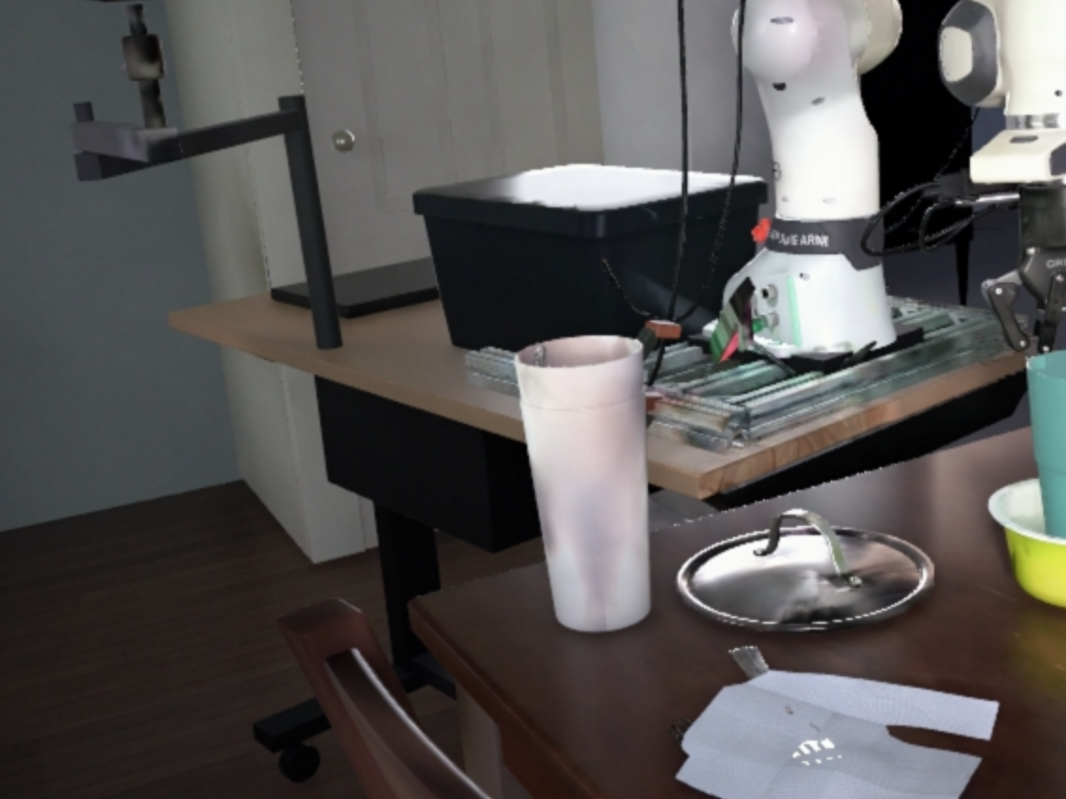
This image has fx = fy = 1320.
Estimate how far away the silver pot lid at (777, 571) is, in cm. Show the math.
Actual size ≈ 19.4 cm
Opposite edges: (678, 571), (935, 571)
Apparent size = 935 - 678 = 257 px
Distance = focal length * actual size / apparent size = 1320 * 19.4 / 257 = 99.6 cm
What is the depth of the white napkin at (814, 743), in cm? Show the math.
Actual size ≈ 16.8 cm
Opposite edges: (685, 733), (980, 758)
Apparent size = sqrt((980 - 685)^2 + (758 - 733)^2) = 296 px
Distance = focal length * actual size / apparent size = 1320 * 16.8 / 296 = 74.9 cm
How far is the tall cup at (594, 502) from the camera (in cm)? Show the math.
Actual size ≈ 21.1 cm
Opposite edges: (576, 337), (608, 631)
Apparent size = sqrt((608 - 576)^2 + (631 - 337)^2) = 296 px
Distance = focal length * actual size / apparent size = 1320 * 21.1 / 296 = 94.1 cm
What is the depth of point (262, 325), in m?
1.923
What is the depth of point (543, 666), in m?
0.893
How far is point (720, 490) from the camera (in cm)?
122.8
